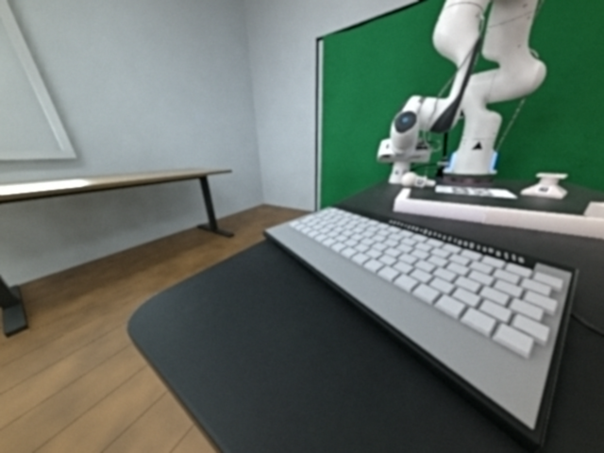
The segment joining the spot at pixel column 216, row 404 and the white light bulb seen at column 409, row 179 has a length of 843 mm.
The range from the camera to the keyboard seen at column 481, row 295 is 165 mm.
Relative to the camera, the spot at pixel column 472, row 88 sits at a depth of 745 mm.
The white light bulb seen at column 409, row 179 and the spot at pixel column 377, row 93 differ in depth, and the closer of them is the white light bulb seen at column 409, row 179.
